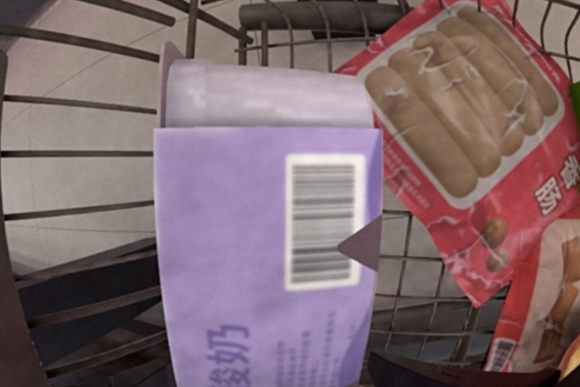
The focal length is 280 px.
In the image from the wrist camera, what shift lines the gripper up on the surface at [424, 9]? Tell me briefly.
Approximately 10.2 centimetres right and 18.6 centimetres up.
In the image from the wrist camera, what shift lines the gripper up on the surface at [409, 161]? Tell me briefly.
Approximately 8.3 centimetres right and 8.7 centimetres up.
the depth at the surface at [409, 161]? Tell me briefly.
Roughly 15.2 centimetres.
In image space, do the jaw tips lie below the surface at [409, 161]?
Yes.
